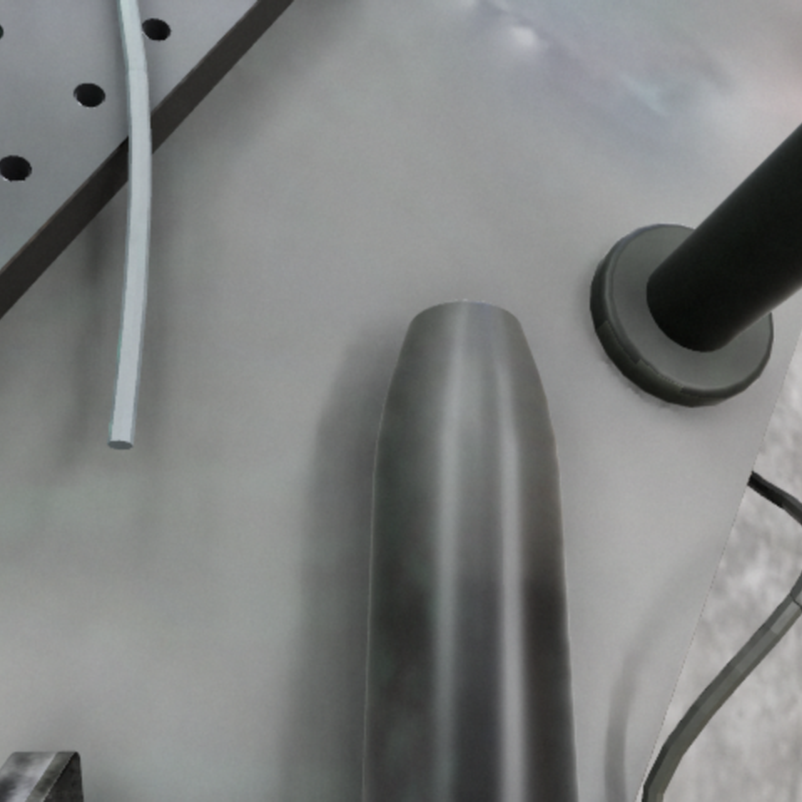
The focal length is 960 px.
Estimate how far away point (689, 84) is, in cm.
29.7
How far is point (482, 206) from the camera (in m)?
0.253
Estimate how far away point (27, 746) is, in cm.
17.2
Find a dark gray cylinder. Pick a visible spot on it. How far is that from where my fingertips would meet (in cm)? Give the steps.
Where the fingertips would meet: at (463, 759), depth: about 12.1 cm
Dark gray cylinder: at (435, 674), depth: about 16.4 cm
Forward = object depth - fingertip depth = 16.4 - 12.1 = 4.3 cm
Right of the fingertips: about -0.4 cm
Down from the fingertips: about 0.2 cm
Total distance = sqrt(forward^2 + right^2 + down^2) = sqrt(4.3^2 + (-0.4)^2 + 0.2^2) = 4.3 cm
